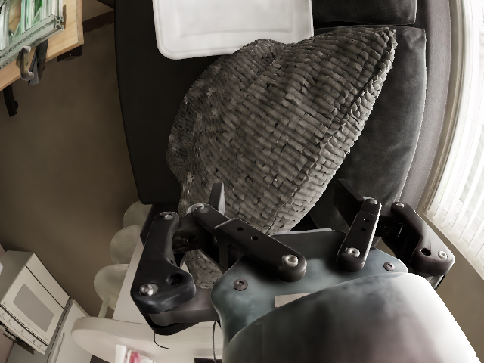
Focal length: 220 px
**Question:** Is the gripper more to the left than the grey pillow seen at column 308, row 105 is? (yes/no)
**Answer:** Yes.

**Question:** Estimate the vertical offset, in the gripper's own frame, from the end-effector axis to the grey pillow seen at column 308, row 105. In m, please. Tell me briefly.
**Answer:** It's 0.057 m up.

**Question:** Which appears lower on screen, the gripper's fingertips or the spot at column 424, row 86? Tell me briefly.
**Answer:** The gripper's fingertips are lower in the photo.

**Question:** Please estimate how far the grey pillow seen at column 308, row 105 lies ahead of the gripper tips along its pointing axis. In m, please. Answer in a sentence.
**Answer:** The gripper's remaining advance to be level with the grey pillow seen at column 308, row 105 is 0.129 m.

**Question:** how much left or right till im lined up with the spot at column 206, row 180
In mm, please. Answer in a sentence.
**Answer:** Seen from the wrist camera, the spot at column 206, row 180 is offset from the fingertips by 89 mm left.

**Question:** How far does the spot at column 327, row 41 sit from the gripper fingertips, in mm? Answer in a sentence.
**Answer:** The gap from the gripper tips to the spot at column 327, row 41 is around 239 mm.

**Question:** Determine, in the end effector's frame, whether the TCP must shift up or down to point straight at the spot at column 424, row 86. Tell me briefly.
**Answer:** Go up.

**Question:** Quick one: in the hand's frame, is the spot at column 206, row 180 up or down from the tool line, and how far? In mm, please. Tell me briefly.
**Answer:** The gripper should go 77 mm down.

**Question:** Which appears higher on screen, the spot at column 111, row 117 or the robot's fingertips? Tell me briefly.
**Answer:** The spot at column 111, row 117 is higher in the camera image.

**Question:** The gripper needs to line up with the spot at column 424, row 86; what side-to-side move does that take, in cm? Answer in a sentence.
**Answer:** The off-center distance of the spot at column 424, row 86 from the gripper centerline is 36.9 cm right.

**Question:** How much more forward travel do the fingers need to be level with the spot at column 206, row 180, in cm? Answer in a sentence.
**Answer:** The forward distance from the fingertips along the approach axis to the spot at column 206, row 180 is 18.8 cm.

